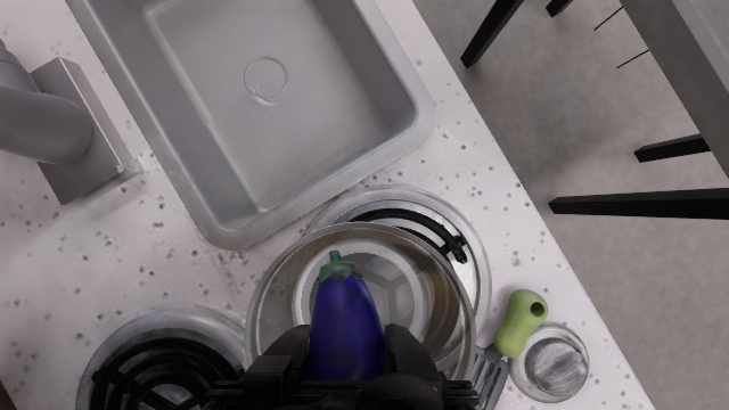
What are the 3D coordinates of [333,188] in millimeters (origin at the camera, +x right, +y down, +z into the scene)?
(-22, -11, 207)

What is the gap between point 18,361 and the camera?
210 mm

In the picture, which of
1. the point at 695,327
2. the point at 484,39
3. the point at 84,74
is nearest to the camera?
the point at 84,74

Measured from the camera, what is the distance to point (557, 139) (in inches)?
31.97

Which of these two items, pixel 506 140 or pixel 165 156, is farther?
pixel 506 140

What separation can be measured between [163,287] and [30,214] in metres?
0.108

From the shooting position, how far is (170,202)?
0.210 metres

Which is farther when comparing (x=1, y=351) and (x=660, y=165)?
(x=660, y=165)

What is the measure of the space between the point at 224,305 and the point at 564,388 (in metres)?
0.234

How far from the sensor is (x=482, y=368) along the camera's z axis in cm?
20.4

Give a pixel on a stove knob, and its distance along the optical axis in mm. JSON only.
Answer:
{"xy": [562, 361], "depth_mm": 194}

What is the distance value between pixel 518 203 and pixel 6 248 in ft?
1.186

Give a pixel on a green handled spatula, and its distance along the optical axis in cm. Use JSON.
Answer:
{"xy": [516, 327], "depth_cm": 18.9}

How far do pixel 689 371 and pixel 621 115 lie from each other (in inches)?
28.10

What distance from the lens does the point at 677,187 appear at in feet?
2.653

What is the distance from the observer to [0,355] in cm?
21.0

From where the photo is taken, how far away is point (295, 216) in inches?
8.15

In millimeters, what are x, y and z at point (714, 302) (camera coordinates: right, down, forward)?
(943, 262, 805)

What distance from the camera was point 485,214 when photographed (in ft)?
0.685
